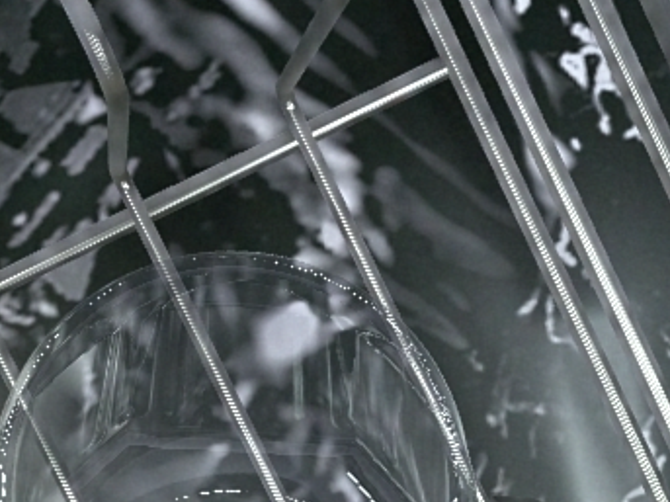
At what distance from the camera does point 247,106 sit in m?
0.273

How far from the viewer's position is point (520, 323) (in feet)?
0.909

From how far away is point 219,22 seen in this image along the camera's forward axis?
0.892ft

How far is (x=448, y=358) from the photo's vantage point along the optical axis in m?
0.277

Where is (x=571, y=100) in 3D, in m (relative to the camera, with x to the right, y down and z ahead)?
(0.043, -0.028, 0.275)

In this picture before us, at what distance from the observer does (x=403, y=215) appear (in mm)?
275

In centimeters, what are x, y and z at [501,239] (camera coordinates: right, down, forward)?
(3.1, -0.2, 27.6)

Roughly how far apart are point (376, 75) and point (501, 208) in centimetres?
3.3

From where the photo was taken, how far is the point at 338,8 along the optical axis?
18.3 centimetres

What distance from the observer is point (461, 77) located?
245 mm

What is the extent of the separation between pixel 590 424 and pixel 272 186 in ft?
0.242

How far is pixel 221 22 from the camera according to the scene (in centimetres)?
27.2

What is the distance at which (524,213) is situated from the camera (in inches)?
9.70

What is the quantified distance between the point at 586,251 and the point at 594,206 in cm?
5.9

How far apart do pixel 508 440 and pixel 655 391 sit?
0.061 m

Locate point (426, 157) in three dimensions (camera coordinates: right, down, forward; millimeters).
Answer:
(17, -17, 275)

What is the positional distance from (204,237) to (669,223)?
8.6 cm
